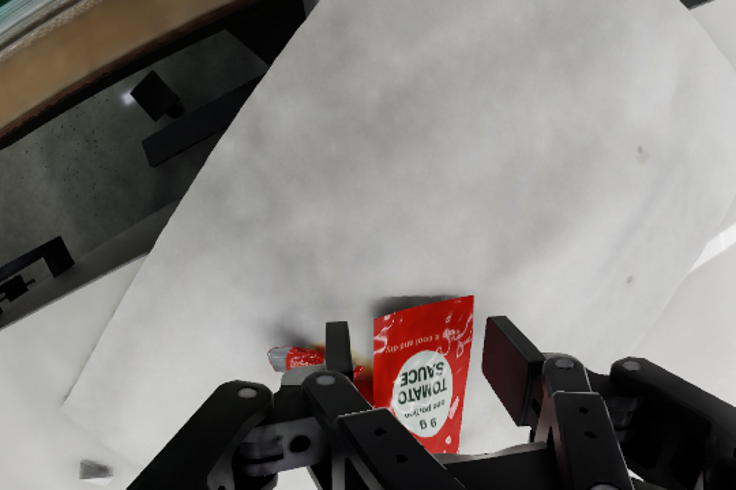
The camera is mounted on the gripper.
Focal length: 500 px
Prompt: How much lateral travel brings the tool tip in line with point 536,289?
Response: Right: 1.8 inches

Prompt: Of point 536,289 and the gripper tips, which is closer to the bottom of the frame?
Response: The gripper tips

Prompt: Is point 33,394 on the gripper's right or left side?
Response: Left

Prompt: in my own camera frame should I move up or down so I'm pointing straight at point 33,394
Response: Down

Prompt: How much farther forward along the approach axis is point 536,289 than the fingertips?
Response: 0.3 inches

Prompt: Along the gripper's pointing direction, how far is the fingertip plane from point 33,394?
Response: 0.5 inches

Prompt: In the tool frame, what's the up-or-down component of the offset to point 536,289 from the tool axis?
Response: Up: 0.6 inches

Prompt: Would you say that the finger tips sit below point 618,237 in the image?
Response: Yes

